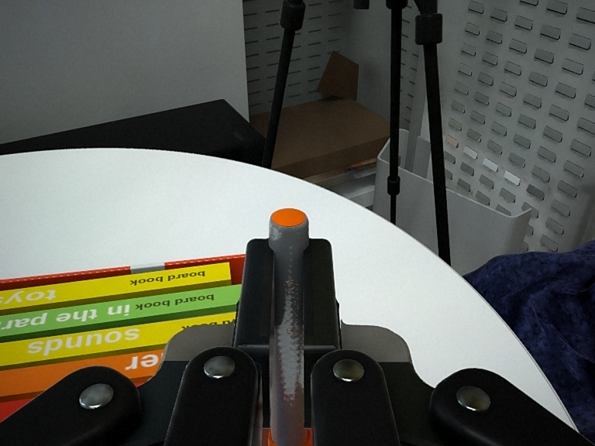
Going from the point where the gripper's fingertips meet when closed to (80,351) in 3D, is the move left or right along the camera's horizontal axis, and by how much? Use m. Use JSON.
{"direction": "left", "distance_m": 0.069}

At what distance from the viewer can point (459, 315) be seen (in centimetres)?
32.4

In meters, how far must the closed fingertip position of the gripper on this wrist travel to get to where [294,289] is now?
0.008

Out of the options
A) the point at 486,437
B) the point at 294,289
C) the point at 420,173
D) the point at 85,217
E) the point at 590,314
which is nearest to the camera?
the point at 486,437

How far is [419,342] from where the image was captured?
307mm

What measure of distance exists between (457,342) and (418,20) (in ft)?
1.636

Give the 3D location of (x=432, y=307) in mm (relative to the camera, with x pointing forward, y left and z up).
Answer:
(330, -80, -50)

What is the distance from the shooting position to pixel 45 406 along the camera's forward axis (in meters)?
0.082

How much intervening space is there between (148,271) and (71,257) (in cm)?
17.6

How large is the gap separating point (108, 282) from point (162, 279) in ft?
0.065

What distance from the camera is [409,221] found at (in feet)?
4.944

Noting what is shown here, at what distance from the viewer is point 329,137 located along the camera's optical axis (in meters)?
1.642

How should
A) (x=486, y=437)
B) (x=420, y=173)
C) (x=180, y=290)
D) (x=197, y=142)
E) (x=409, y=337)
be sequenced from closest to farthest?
(x=486, y=437)
(x=180, y=290)
(x=409, y=337)
(x=197, y=142)
(x=420, y=173)

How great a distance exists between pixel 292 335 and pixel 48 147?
3.176 ft

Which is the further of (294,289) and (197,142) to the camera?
(197,142)

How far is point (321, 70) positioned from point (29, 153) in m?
1.462

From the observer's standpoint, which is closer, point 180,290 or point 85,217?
point 180,290

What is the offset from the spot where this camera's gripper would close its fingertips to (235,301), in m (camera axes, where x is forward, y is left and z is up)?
(0.068, 0.021, -0.017)

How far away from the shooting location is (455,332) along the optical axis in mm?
313

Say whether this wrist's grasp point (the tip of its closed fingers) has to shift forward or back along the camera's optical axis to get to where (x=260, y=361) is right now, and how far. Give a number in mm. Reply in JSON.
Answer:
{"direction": "back", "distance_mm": 36}

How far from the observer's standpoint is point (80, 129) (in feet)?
3.407

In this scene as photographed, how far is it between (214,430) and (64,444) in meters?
0.021

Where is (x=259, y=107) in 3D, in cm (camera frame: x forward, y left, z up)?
(179.3, 12.1, 37.3)

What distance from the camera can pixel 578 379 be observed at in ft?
1.489

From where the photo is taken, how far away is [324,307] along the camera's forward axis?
0.347 ft

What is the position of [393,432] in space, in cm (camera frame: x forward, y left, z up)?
(7.9, -1.4, -3.0)
